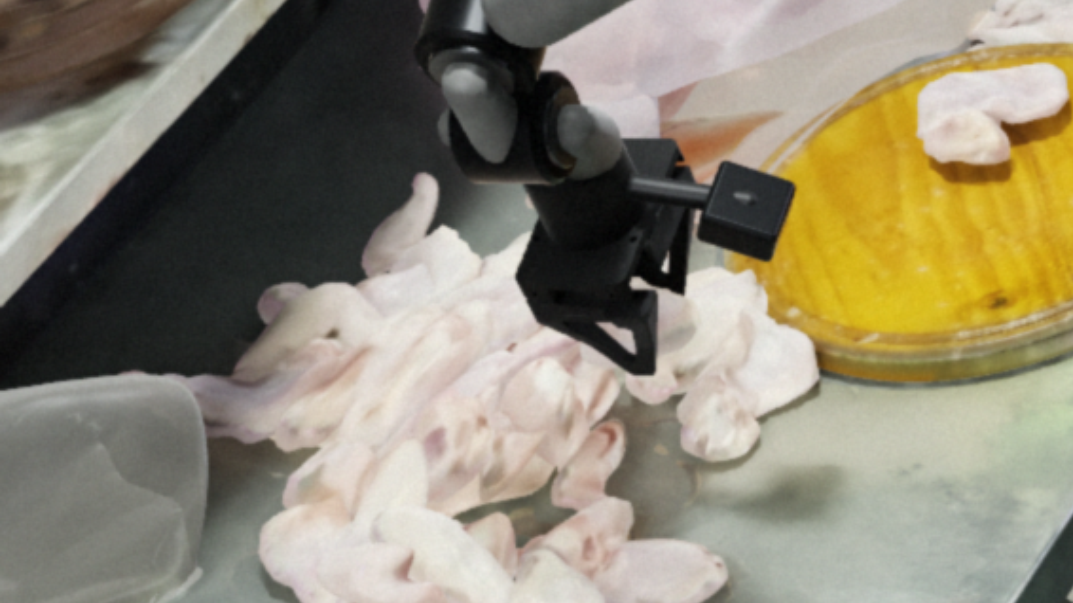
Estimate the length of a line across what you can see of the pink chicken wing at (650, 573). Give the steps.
Real size ≈ 7.1 cm
Edges: (599, 573), (727, 573)
Size in pixels = 727 − 599 = 128 px
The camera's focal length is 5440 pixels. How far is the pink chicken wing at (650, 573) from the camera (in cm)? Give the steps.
Distance from the camera = focal length × real size ÷ size in pixels = 5440 × 7.1 ÷ 128 = 301.8 cm
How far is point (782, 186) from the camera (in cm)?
282.6
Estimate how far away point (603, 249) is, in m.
2.84
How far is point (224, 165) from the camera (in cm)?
333.7
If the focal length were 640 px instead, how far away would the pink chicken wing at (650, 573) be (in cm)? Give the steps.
Distance from the camera = focal length × real size ÷ size in pixels = 640 × 7.1 ÷ 128 = 35.5 cm
